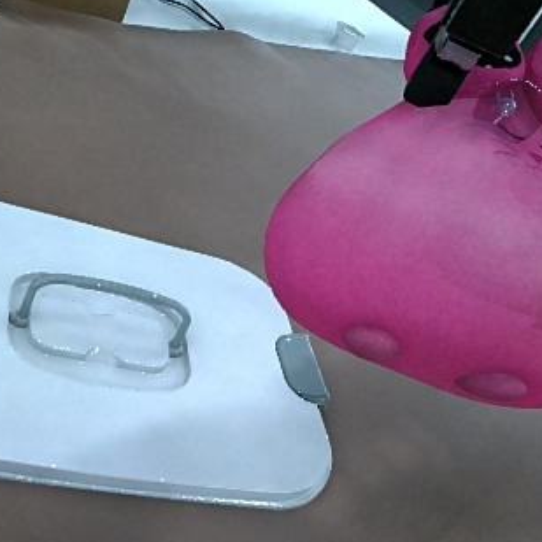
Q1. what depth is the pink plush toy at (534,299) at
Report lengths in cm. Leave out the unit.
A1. 33.4

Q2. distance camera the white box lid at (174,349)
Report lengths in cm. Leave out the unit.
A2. 50.2

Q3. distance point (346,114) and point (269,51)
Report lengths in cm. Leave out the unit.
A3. 16.5

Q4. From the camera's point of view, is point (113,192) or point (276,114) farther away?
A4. point (276,114)

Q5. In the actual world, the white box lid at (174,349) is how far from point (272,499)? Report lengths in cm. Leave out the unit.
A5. 12.5

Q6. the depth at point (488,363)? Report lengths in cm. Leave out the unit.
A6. 35.1

